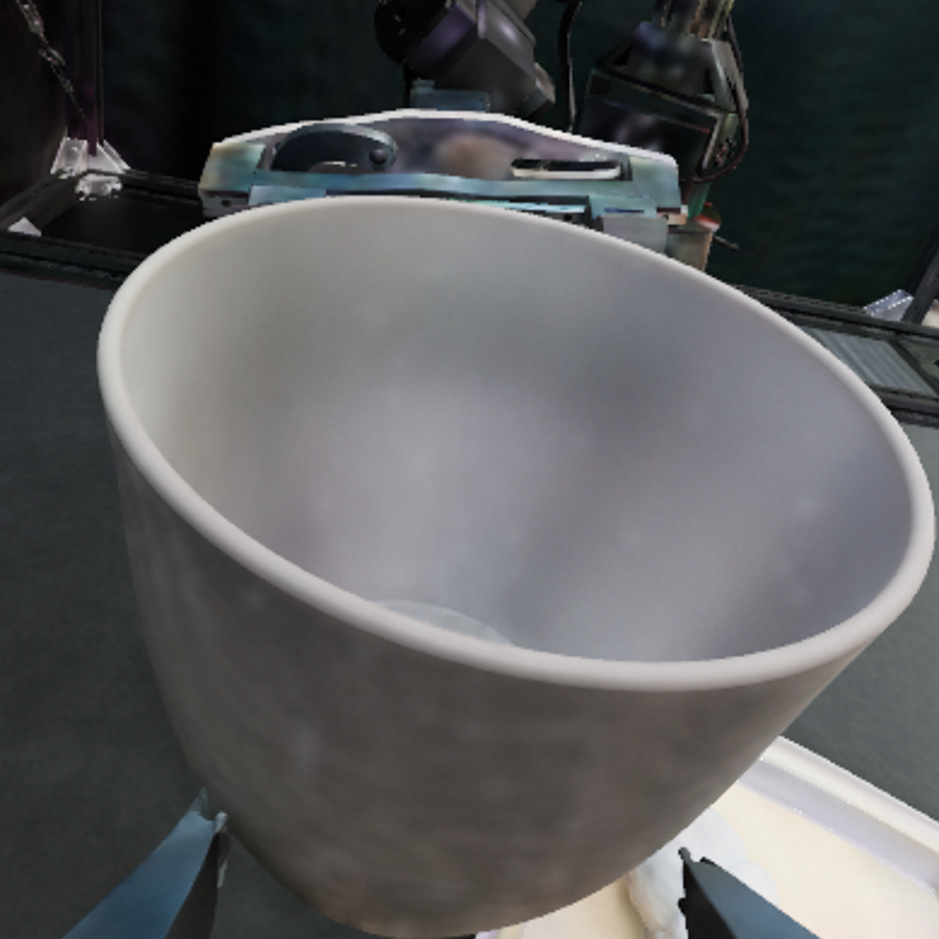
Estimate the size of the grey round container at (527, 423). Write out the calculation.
Real size ≈ 11.8 cm
Edge pixels: (176, 237), (727, 789)
Size in the image = √((727 - 176)² + (789 - 237)²) = 780 px
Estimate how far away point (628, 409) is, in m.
0.187
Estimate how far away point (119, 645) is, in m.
0.302
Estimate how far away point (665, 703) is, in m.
0.081
